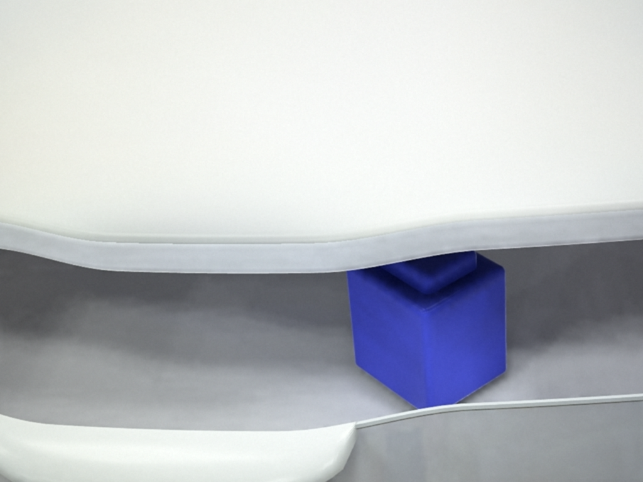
Prompt: Find the depth of the point at (235,221). Report lengths in millimetres.
Response: About 308 mm.

Prompt: How far away from the viewer does the point at (248,187) sit, in millimetres?
Response: About 321 mm.

Prompt: Report the depth difference of the point at (154,344) with respect to the point at (443,353). Report lengths in millimetres.
Response: About 58 mm.

Prompt: Where along the depth axis is the point at (470,388), counting from the camera, in millimetres?
Response: About 360 mm.

Prompt: What depth does the camera see the point at (565,56) at, in millimetres?
Response: About 370 mm.

Prompt: I'd like the distance from the camera to the point at (361,336). Report lengths in millimetres.
Response: About 367 mm.

